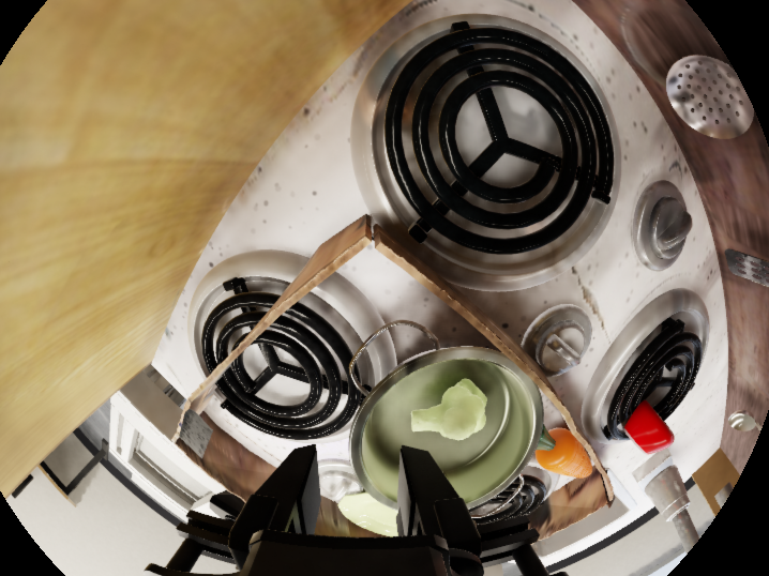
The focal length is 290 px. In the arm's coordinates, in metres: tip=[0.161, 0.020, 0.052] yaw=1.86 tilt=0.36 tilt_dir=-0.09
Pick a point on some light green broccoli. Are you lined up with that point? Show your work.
Light green broccoli: at (471, 418)
Where the gripper would land: (375, 396)
Gap right in the image ≈ 0.044 m
Gap up in the image ≈ 0.009 m (measured parallel to the ground, though from here the point appears below the landing spot)
Image right, in the arm's axes = (cos(yaw), sin(yaw)) = (cos(1.86), sin(1.86)) = (-0.285, 0.958)
Image up, in the arm's axes = (-sin(yaw), cos(yaw)) = (-0.958, -0.285)
Move = gap right * image right + gap up * image up = 0.044 * (-0.285, 0.958) + 0.009 * (-0.958, -0.285) = (-0.021, 0.040) m
New position = tip + move = (0.161, 0.020) + (-0.021, 0.040) = (0.140, 0.060) m
Distance to move = sqrt((-0.021)^2 + 0.040^2) = 0.045 m
Lined up (within 0.02 m)? 0.045 >= 0.02, so no
